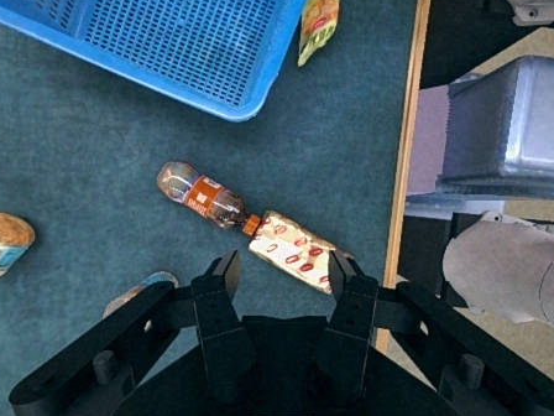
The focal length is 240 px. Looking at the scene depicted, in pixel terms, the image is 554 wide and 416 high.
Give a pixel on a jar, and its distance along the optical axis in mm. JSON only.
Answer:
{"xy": [3, 235], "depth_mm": 336}

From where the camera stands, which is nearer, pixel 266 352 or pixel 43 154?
pixel 266 352

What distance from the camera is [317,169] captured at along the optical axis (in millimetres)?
418

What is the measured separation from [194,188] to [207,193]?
1.9 centimetres

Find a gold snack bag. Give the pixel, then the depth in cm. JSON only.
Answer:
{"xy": [312, 251], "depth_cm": 38.5}

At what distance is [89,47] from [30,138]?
212 mm

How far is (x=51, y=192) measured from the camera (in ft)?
1.29

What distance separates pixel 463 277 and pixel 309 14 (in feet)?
1.57

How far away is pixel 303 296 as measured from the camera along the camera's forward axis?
1.387 feet

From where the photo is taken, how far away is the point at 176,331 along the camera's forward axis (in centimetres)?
10.7

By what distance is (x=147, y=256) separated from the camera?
405mm

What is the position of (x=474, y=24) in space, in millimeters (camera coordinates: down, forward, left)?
(-333, 465, -362)

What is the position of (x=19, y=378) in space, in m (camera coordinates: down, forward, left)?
(0.292, 0.397, 0.439)

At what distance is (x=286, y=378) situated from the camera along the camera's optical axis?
6.1cm

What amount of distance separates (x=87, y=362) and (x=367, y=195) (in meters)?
0.42

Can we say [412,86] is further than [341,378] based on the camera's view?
Yes

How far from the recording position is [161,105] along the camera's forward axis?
401 mm

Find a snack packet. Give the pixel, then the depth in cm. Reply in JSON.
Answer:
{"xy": [315, 34], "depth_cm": 36.7}

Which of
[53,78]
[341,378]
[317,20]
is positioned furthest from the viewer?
[53,78]

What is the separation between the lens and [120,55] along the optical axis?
390 mm

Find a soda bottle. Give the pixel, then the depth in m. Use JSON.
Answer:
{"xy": [208, 203], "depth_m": 0.353}
